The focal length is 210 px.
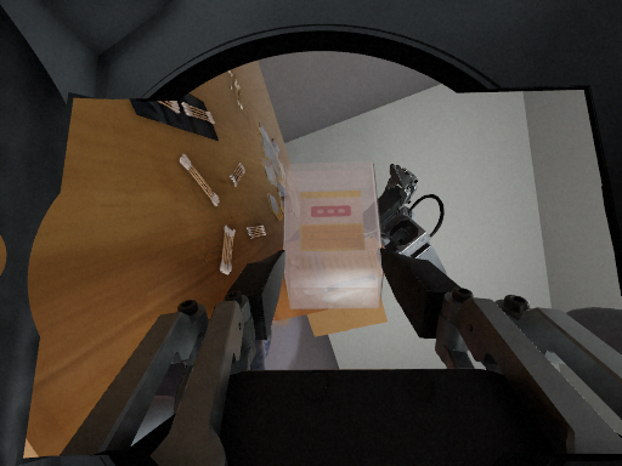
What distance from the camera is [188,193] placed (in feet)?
0.785

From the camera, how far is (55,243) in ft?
0.394

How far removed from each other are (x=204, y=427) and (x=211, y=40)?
43 mm

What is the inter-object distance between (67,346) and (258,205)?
1.106 feet

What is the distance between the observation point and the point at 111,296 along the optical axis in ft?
0.456

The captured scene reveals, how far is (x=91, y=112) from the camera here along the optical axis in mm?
160

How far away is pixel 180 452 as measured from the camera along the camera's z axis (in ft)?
0.088

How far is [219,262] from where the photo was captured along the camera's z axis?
0.843 feet

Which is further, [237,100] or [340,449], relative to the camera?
[237,100]

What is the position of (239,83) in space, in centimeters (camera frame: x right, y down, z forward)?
(-18.5, -39.1, 54.1)

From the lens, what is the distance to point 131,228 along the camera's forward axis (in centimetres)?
16.5

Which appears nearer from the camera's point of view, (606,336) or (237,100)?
(606,336)

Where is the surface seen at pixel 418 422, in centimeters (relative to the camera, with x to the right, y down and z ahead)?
(1.8, 3.1, 3.4)

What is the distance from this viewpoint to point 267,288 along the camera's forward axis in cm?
8.3

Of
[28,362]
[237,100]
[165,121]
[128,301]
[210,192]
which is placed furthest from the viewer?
[237,100]

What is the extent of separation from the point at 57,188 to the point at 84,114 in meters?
0.228

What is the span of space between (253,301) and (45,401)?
126 millimetres
